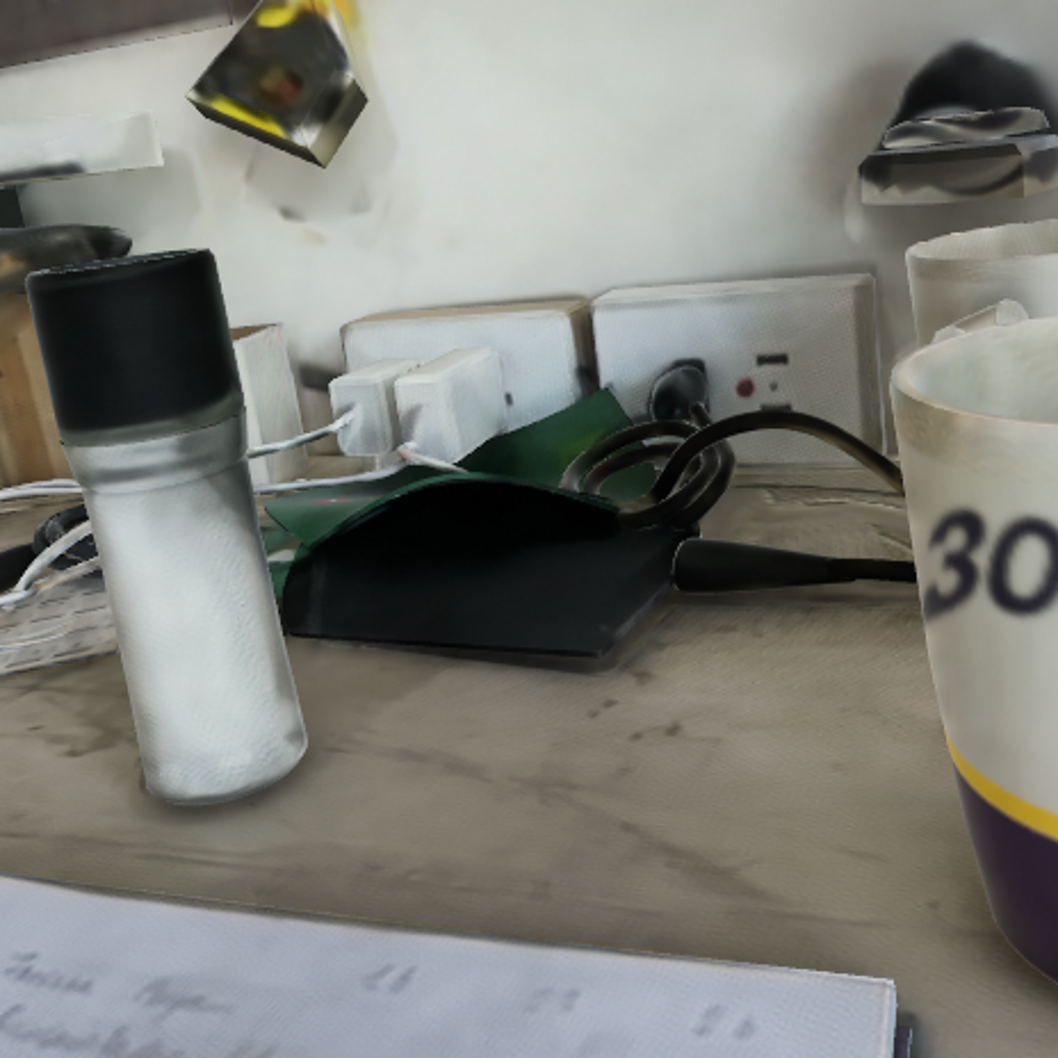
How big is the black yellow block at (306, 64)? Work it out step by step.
Physical span ≈ 7.0 cm
Edges: (251, 136), (343, 18)
Span in the image = √((343 - 251)² + (136 - 18)²) = 150 px
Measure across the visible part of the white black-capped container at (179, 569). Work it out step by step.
Physical span ≈ 9.3 cm
Edges: (155, 437), (223, 802)
Span in the image = √((223 - 155)² + (802 - 437)²) = 371 px
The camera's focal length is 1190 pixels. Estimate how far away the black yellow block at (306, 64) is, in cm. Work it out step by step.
Depth = focal length · physical span / span in the image = 1190 · 7.0 / 150 = 55.5 cm
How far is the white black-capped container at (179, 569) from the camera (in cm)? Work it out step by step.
Depth = focal length · physical span / span in the image = 1190 · 9.3 / 371 = 29.8 cm
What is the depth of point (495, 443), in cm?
54.9
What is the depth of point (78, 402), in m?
0.272
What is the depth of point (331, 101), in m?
0.526
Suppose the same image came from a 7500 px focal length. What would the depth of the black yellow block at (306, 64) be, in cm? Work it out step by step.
Depth = focal length · physical span / span in the image = 7500 · 7.0 / 150 = 350.0 cm
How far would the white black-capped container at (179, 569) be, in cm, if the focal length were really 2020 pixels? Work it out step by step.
Depth = focal length · physical span / span in the image = 2020 · 9.3 / 371 = 50.6 cm
